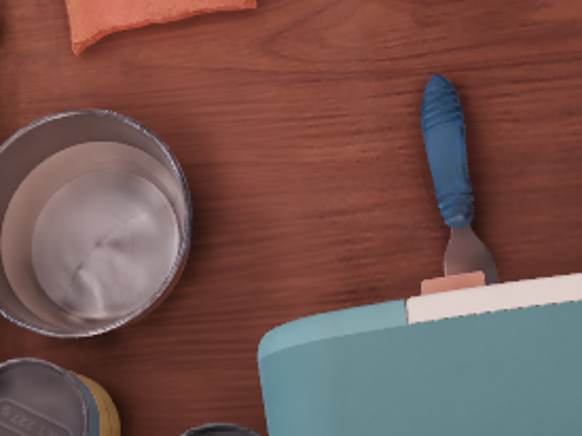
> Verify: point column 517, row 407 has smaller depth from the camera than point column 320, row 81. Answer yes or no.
yes
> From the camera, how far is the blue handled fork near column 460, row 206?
59.3 centimetres
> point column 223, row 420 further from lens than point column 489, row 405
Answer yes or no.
yes
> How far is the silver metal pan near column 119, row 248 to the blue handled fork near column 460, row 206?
18.5 centimetres
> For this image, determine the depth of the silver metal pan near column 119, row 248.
62.8 centimetres
